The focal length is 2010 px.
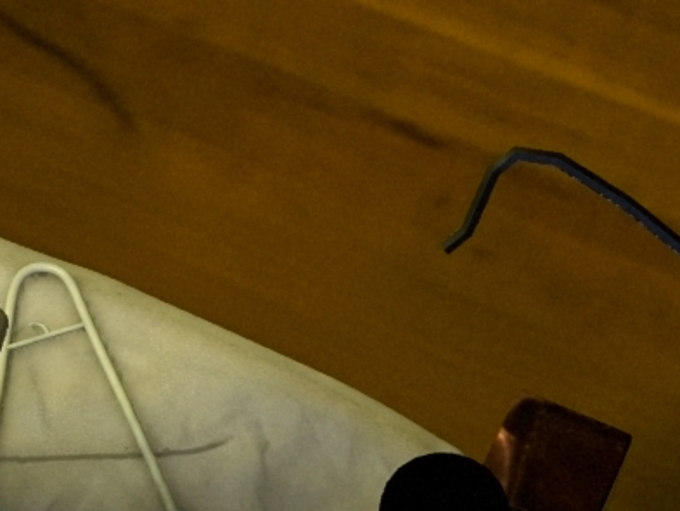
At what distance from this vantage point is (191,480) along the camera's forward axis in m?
1.267

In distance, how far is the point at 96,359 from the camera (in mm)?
1312

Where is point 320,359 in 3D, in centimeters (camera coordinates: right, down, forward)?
(-1.9, 10.5, 203.3)

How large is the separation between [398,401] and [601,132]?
0.411m

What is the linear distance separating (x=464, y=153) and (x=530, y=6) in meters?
0.227

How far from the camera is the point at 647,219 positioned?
490mm

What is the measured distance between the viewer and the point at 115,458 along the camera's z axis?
127.2 centimetres

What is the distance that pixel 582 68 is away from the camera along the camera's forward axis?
225.3cm

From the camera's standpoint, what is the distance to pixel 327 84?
2225 mm

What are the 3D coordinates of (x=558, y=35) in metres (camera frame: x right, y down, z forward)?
(0.248, -0.250, 2.277)

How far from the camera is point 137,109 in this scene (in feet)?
7.201

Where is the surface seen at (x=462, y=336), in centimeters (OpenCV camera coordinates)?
(12.6, 8.3, 205.4)

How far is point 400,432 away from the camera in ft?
4.266

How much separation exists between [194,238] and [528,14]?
484 millimetres

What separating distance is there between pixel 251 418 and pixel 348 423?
0.062 m

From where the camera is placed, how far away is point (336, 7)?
2.285m
